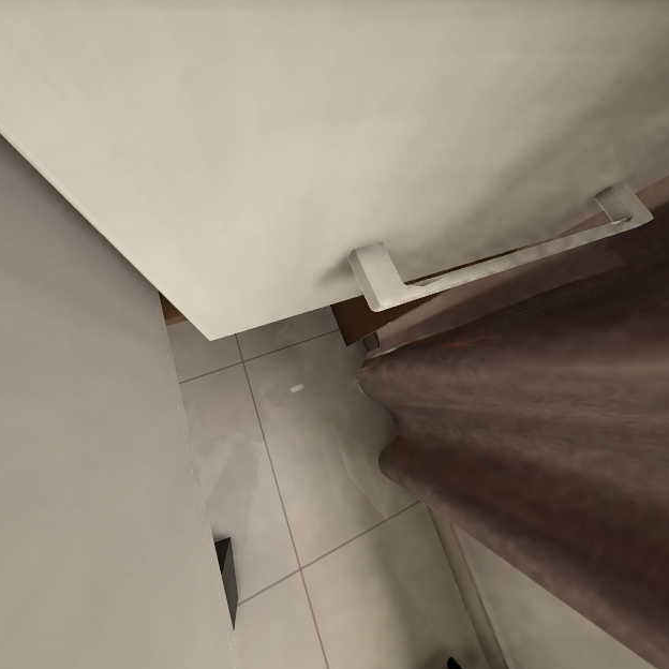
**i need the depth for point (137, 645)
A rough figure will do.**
6 centimetres

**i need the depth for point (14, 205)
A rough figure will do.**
5 centimetres

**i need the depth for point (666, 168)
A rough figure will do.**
20 centimetres

